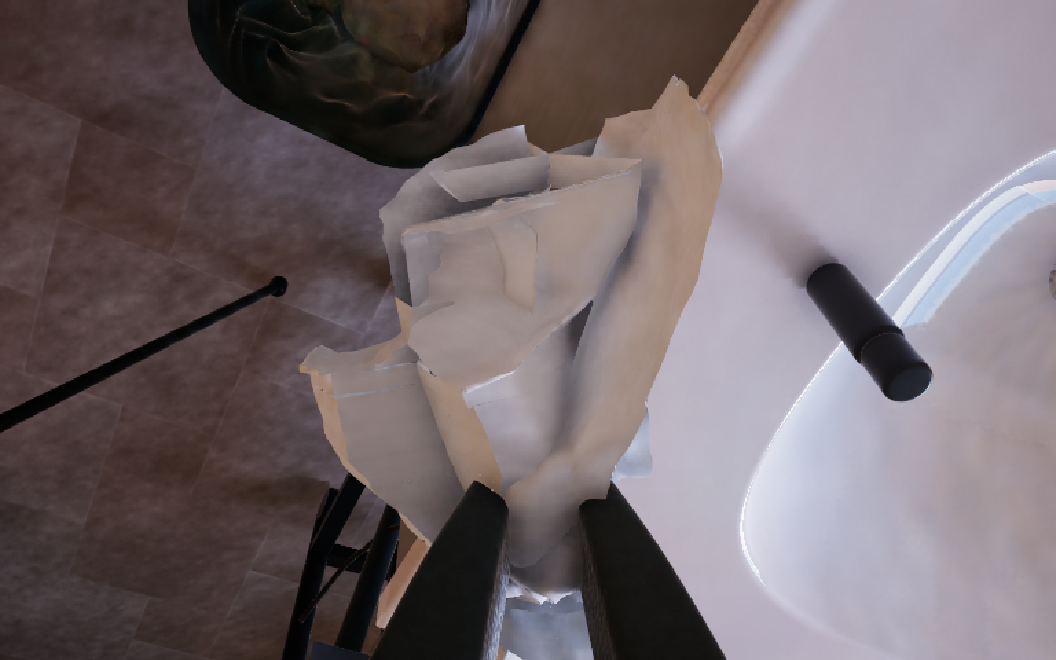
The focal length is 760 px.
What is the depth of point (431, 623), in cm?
10.6
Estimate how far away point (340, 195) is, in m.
1.077
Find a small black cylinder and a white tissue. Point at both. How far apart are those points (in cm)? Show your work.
Small black cylinder: pixel (880, 360), depth: about 23.7 cm
White tissue: pixel (516, 409), depth: about 12.5 cm
Gap in the image plane: about 11.2 cm
Depth gap = 23.7 - 12.5 = 11.2 cm
Distance = sqrt(gap in the image plane^2 + depth gap^2) = sqrt(11.2^2 + 11.2^2) = 15.8 cm
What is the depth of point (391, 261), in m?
0.140
